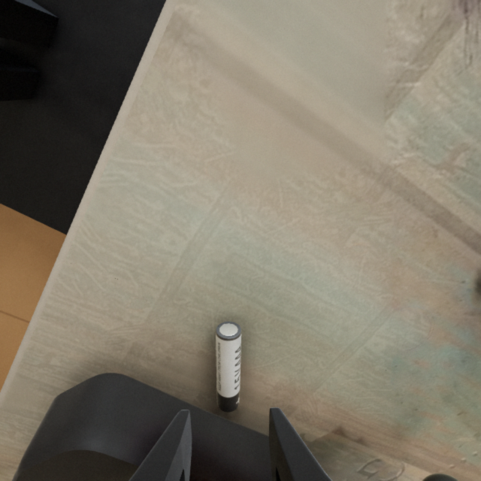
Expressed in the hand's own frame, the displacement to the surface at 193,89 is 1cm left, 10cm up and 3cm forward.
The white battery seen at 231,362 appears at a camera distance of 13cm.
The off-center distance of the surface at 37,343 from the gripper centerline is 8cm left.
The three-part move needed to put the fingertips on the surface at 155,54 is 2cm left, 11cm up and 2cm forward.
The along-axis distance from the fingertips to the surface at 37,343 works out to 4cm.
